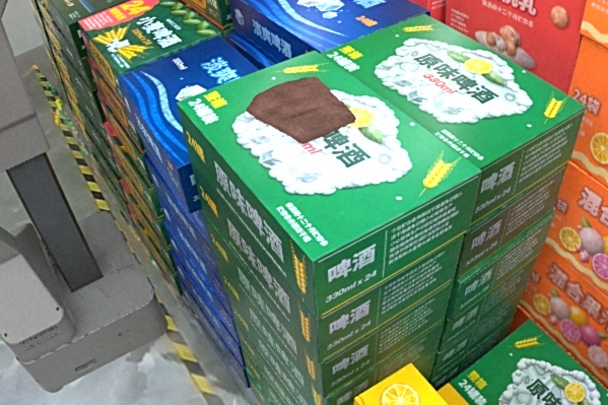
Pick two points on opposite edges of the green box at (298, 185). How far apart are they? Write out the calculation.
True span ≈ 29.1 cm
Edges: (244, 228), (397, 108)
Span in pixels = √((397 - 244)² + (228 - 108)²) = 194 px
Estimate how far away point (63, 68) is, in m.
2.169
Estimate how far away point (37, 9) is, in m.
2.319
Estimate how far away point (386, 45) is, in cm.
99.2
